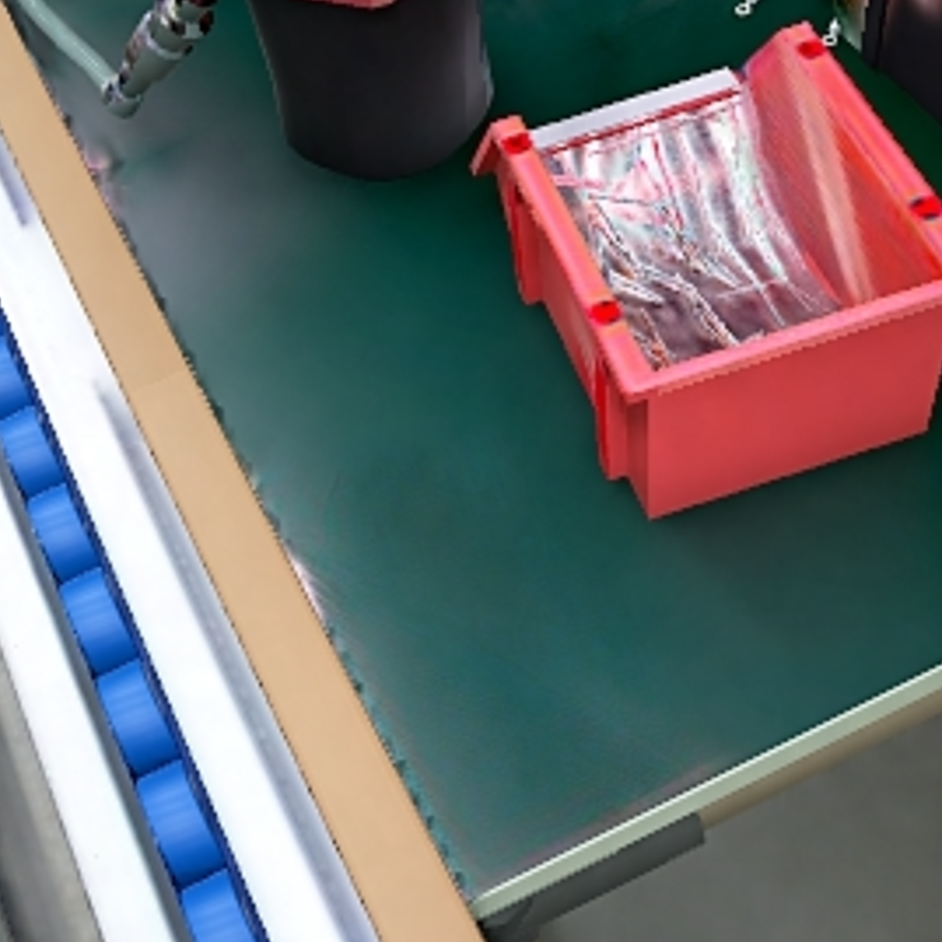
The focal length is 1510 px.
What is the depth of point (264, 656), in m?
0.432
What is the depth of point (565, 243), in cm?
44.5
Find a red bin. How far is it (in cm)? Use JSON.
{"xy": [880, 337], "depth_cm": 42.4}
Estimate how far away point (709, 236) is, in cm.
52.1
